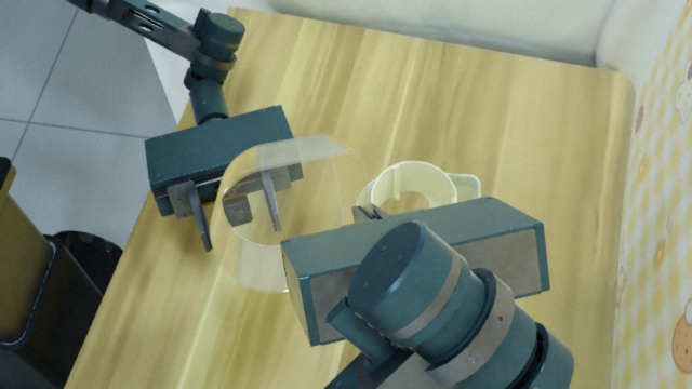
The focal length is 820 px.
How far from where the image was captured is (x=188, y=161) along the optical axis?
82.8 cm

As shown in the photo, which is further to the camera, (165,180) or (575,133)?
(575,133)

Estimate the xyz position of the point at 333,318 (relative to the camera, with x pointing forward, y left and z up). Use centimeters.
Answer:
(33.9, 0.5, -5.1)

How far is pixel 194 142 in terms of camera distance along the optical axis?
85.4 centimetres

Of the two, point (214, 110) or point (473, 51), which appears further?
point (473, 51)

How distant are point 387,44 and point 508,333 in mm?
872

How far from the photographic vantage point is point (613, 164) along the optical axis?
1.05 m

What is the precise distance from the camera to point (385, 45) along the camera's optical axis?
45.69 inches

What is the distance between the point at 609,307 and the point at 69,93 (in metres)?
1.54

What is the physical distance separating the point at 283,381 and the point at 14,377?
343 millimetres

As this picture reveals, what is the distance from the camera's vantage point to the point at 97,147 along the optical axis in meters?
1.98

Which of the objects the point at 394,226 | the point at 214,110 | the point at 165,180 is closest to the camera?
the point at 394,226

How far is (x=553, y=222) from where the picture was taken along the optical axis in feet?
3.33

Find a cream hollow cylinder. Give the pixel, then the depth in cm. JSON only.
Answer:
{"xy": [406, 174], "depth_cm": 82.4}

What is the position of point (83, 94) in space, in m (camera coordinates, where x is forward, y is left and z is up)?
(2.061, 0.659, 0.251)

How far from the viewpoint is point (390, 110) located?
1106 mm

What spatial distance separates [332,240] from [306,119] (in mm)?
596

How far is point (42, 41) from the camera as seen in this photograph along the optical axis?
2.15m
